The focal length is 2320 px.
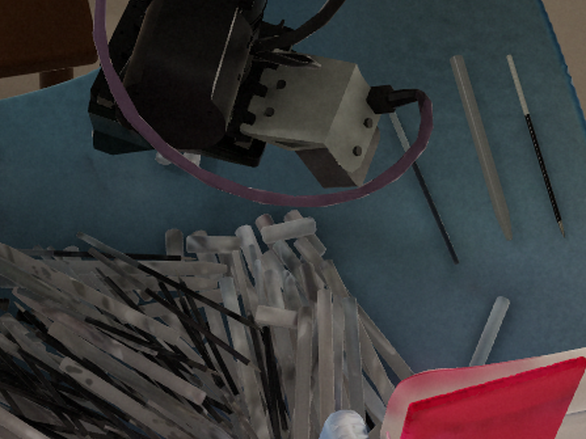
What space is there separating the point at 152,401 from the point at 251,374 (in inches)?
2.41

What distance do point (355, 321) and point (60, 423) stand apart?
0.591 feet

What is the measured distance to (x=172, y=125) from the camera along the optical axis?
3.821 ft

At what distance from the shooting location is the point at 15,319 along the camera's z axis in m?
1.357

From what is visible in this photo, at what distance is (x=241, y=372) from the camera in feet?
4.376

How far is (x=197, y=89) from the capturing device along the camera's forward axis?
3.722ft

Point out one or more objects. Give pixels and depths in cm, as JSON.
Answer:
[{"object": "thin black rod", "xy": [39, 393], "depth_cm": 131.9}]

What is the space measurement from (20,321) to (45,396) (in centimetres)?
6.3

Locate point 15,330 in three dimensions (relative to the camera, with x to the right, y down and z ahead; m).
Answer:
(-0.160, 0.064, 1.332)

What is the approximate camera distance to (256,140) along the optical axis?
50.44 inches

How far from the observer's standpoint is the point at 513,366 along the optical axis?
3.555 feet

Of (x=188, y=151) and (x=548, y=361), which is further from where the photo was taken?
(x=188, y=151)

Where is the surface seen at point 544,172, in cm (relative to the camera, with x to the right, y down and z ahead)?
(15.6, -2.9, 144.4)

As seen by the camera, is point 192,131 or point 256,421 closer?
point 192,131

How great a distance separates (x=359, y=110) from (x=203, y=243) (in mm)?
155

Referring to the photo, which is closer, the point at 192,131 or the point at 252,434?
the point at 192,131

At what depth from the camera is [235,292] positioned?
1353mm

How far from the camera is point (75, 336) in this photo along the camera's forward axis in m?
1.328
